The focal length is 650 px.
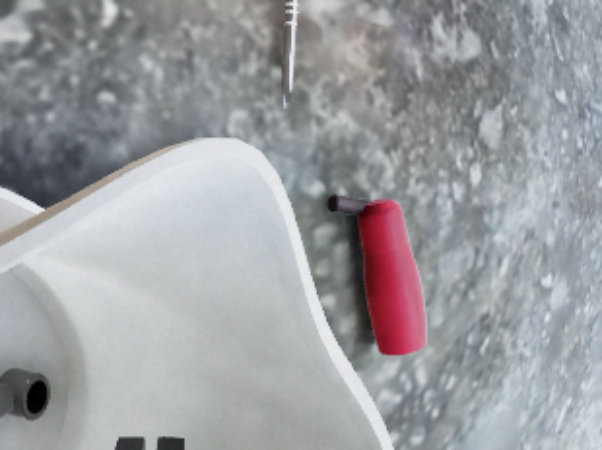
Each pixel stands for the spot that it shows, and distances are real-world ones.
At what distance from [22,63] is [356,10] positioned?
0.651 feet

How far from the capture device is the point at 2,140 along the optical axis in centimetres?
24.6

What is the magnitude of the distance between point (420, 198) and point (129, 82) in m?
0.21

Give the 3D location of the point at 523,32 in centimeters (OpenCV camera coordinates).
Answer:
(18.0, -15.4, 48.3)

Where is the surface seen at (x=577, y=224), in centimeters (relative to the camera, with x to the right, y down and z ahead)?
(25.6, -0.4, 56.1)

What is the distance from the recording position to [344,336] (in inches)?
14.93

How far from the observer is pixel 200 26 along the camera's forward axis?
11.90 inches

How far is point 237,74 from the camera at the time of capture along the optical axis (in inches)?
12.51

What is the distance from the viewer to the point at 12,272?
0.21m

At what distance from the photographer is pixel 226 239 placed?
0.08 metres

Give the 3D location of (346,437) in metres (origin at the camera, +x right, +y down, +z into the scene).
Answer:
(0.008, 0.035, 0.104)

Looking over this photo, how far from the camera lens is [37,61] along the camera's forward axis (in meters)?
0.25

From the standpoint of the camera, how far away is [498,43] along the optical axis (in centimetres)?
46.0

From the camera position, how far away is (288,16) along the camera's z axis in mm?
319
